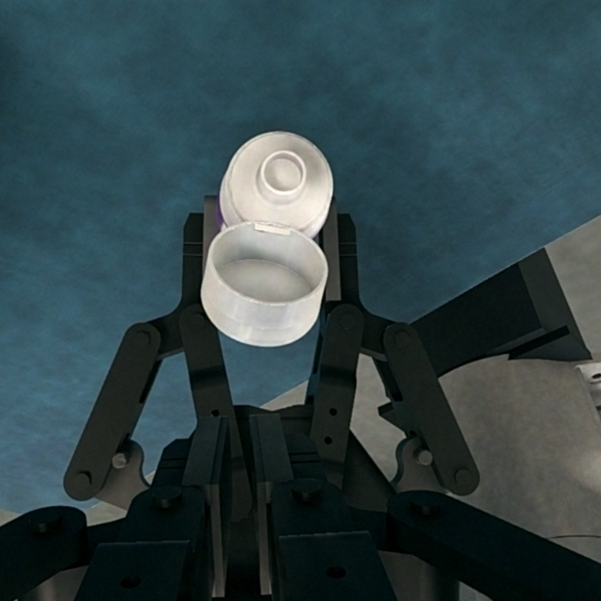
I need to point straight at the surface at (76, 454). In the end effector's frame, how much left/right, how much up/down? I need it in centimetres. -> Move the gripper 5.2 centimetres left and 2.3 centimetres down.
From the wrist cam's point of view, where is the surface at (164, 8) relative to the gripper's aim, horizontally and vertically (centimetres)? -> Just 3.4 centimetres left and 13.6 centimetres up.
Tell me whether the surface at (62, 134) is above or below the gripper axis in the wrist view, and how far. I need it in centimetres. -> Jog 8.2 centimetres up.
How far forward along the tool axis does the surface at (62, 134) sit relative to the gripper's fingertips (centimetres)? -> The surface at (62, 134): 23.7 centimetres.
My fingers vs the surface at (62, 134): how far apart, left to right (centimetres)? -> Maybe 9.5 centimetres left.
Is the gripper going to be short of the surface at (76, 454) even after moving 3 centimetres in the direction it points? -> Yes.
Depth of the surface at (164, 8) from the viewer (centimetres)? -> Roughly 31.4 centimetres.
